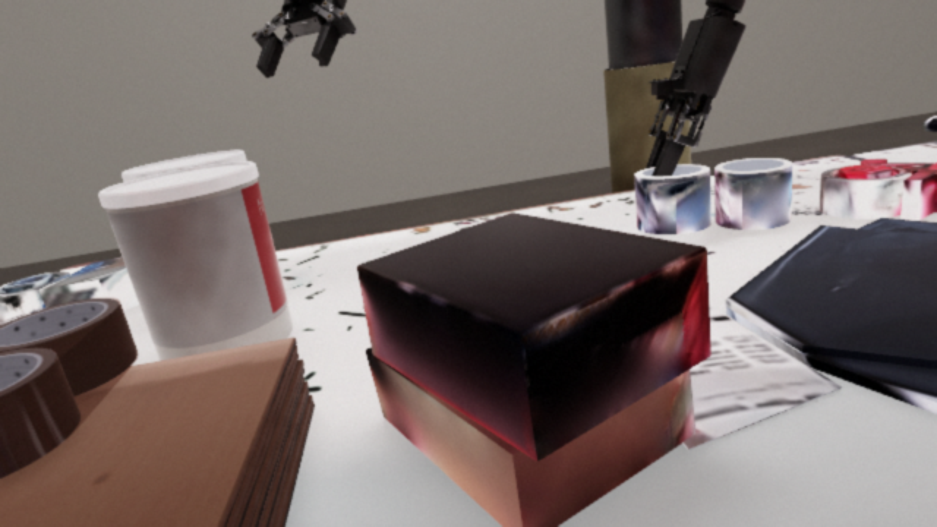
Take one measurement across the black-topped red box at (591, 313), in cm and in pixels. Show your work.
Actual size ≈ 20.1 cm
Edge pixels: (407, 376), (708, 274)
Size in the image = √((708 - 407)² + (376 - 274)²) = 318 px
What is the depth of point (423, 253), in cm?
43.0
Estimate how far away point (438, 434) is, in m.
0.39
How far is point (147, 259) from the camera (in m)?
0.58
